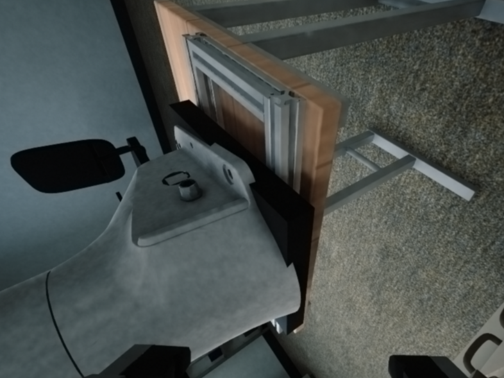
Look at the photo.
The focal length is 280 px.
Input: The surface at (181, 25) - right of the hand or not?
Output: nope
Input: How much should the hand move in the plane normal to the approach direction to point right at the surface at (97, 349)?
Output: Shift 11.3 cm to the left and 3.4 cm down.
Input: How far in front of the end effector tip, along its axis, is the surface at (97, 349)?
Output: Looks like 8.0 cm.
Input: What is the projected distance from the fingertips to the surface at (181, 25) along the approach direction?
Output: I'd say 22.0 cm.
